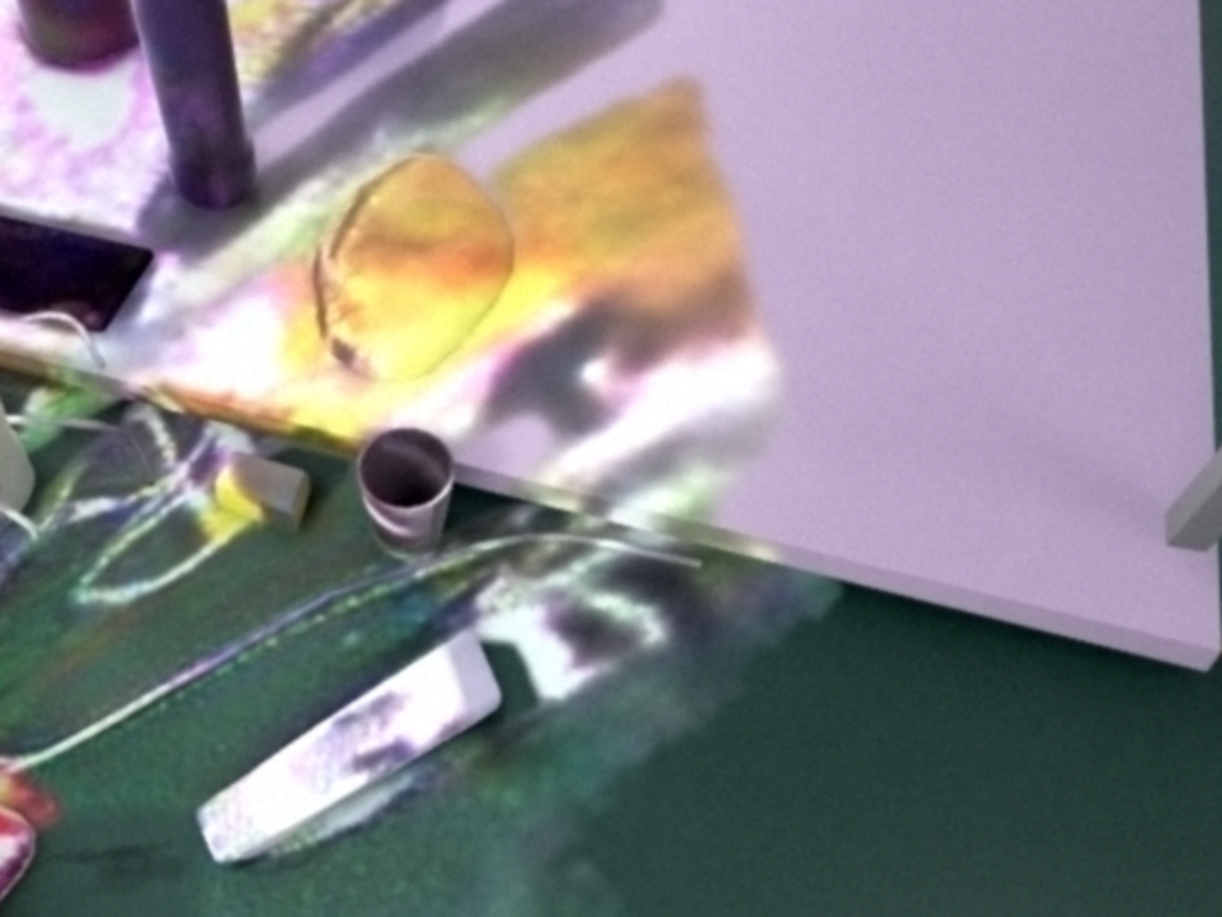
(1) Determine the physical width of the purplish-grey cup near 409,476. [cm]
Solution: about 5.1 cm
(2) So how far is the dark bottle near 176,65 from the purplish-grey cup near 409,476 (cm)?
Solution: about 29.3 cm
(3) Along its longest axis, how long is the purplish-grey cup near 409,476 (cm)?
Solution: about 8.5 cm
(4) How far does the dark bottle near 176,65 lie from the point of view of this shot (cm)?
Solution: about 95.3 cm
